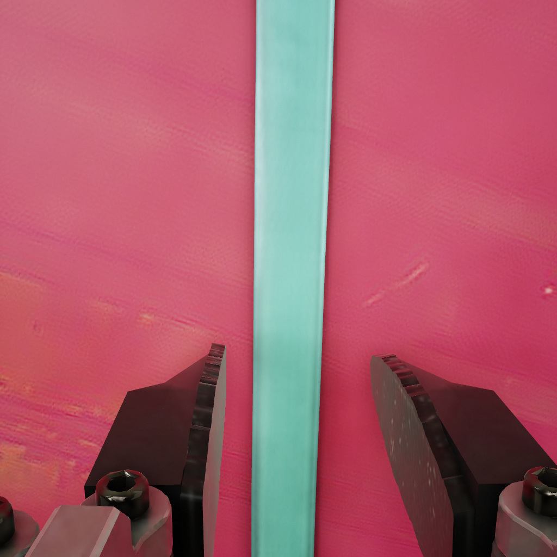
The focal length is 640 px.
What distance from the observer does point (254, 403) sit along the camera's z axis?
6.00 inches

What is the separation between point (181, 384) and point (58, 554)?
0.053 m

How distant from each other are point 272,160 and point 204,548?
0.278 ft

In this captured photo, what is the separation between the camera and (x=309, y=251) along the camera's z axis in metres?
0.144

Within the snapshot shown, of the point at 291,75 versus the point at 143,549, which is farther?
the point at 291,75

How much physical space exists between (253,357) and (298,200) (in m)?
0.038

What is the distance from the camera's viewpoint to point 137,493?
65mm

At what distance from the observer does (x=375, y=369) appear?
0.419 feet

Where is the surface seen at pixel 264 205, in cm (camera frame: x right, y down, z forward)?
(-0.3, -1.6, 14.1)

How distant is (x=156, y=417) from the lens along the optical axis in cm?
9.0

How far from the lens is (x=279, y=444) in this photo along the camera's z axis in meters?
0.155

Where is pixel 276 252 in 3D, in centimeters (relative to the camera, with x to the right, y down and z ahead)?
(0.0, -0.6, 14.3)

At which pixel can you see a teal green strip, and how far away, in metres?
(287,210), 0.141 metres

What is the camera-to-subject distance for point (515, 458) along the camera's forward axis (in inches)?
3.18

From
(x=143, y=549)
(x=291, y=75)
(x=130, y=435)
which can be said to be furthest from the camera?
(x=291, y=75)

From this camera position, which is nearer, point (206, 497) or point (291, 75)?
point (206, 497)

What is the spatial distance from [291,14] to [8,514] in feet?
0.350

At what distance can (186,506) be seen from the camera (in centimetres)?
7.4
